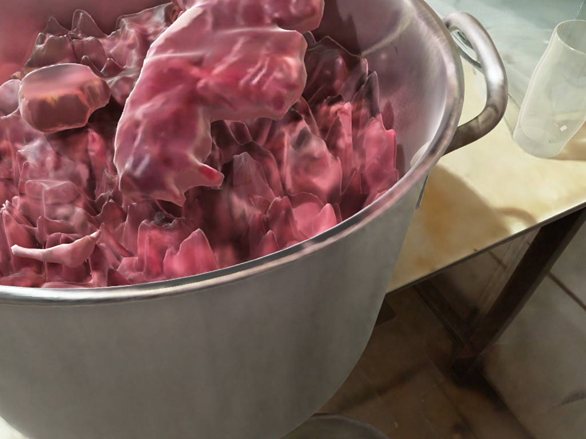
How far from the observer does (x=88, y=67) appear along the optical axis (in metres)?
0.32

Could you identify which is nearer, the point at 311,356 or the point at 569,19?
the point at 311,356

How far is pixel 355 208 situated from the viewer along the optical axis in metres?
0.35

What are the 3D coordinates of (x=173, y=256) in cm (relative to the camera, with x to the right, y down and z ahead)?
(-5.9, 1.8, 25.4)

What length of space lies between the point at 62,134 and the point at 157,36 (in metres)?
0.12

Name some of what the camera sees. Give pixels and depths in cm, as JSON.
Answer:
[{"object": "red raw meat strip", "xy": [174, 145], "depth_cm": 24.1}]

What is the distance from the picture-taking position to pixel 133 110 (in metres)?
0.25

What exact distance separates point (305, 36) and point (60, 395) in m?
0.30

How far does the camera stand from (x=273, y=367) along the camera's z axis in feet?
0.81

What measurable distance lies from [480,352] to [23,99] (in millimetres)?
1204

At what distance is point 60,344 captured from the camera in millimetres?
193

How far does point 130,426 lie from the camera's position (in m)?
0.26

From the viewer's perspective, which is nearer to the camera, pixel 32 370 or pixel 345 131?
pixel 32 370

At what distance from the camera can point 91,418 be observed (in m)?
0.25

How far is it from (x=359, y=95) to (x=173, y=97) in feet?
0.51

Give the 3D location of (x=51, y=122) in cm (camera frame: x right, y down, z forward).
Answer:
(-14.2, -5.7, 30.2)

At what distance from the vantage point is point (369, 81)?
13.64 inches

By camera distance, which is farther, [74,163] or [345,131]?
[345,131]
